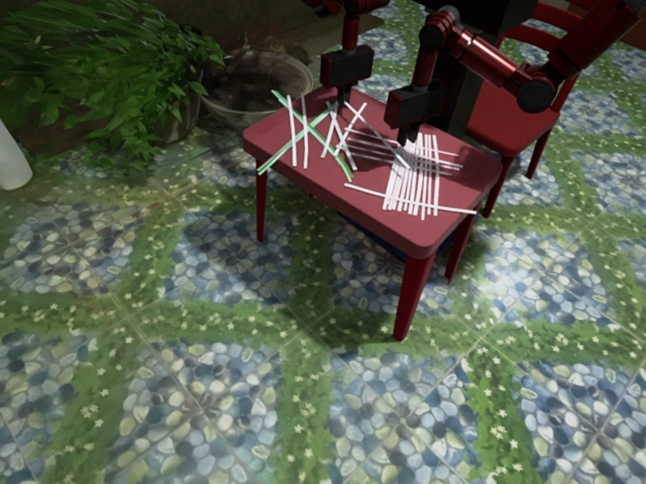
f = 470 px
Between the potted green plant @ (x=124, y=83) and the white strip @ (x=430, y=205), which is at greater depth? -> potted green plant
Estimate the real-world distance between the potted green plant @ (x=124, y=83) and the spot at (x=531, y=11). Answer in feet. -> 4
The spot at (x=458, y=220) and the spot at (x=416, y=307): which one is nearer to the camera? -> spot at (x=458, y=220)
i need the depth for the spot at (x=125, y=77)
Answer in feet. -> 6
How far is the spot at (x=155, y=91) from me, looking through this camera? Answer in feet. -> 6
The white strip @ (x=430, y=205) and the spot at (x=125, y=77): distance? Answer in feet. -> 4
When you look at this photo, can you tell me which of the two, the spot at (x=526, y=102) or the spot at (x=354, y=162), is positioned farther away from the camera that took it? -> spot at (x=354, y=162)
